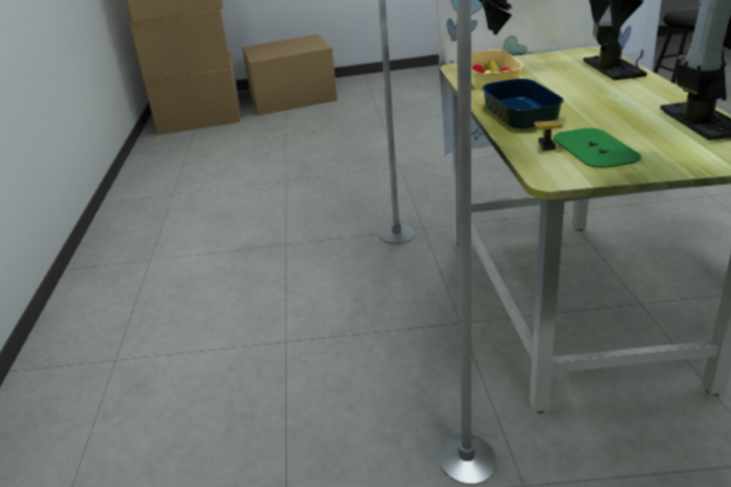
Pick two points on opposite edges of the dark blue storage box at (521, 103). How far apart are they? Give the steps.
True size ≈ 22.1 cm
Edge pixels: (485, 103), (562, 103)
Size in the image = 562 - 485 = 77 px
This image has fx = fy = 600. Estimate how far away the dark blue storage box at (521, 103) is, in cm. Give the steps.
Depth = focal length * true size / size in the image = 600 * 22.1 / 77 = 172.2 cm
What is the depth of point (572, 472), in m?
1.51
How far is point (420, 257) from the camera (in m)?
2.40
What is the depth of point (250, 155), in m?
3.49
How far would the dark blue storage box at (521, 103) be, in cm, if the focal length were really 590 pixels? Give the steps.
Depth = focal length * true size / size in the image = 590 * 22.1 / 77 = 169.3 cm
